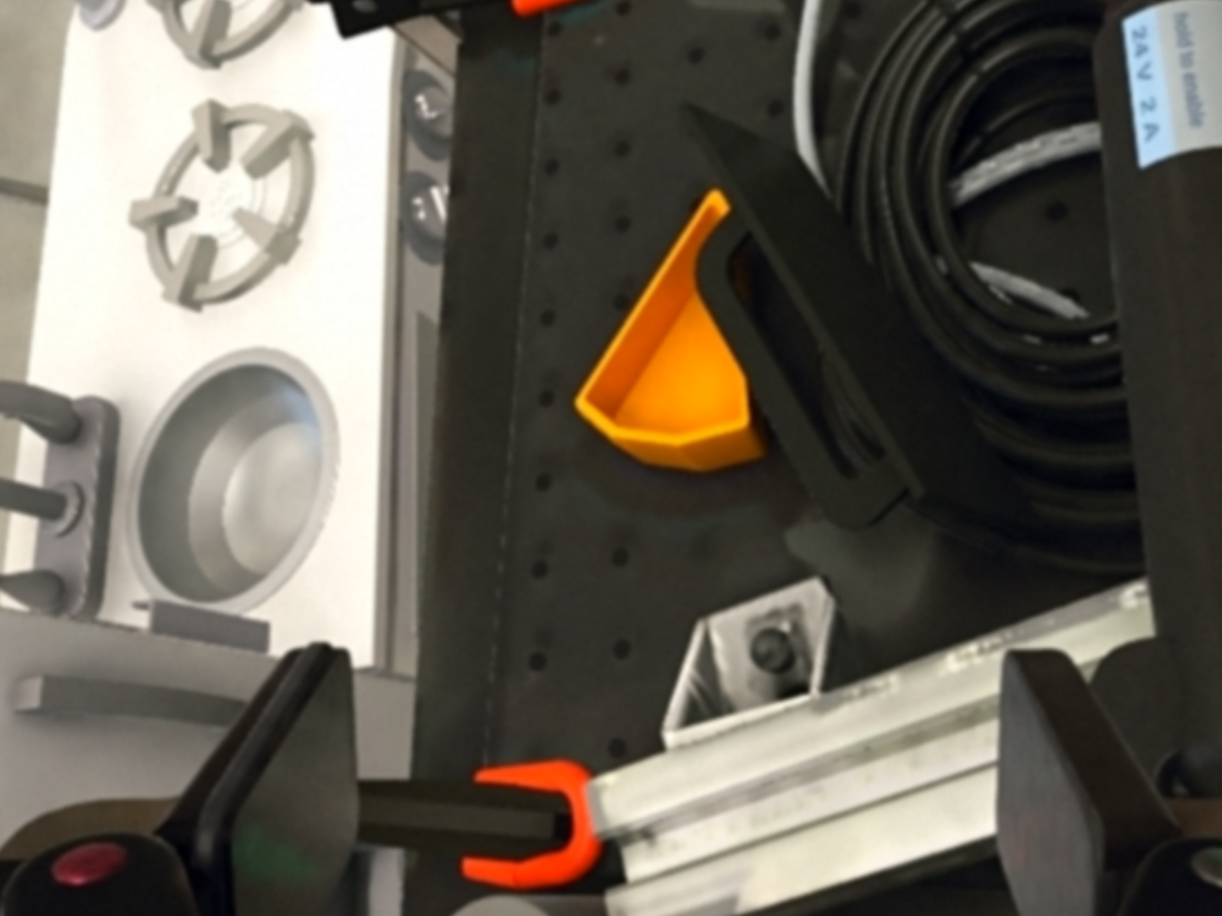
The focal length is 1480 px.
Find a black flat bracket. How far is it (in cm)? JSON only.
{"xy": [980, 480], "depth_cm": 32.8}
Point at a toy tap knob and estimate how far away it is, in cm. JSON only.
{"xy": [19, 588], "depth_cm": 86.7}
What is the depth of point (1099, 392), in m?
0.336
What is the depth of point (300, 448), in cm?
93.2
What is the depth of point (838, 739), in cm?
32.4
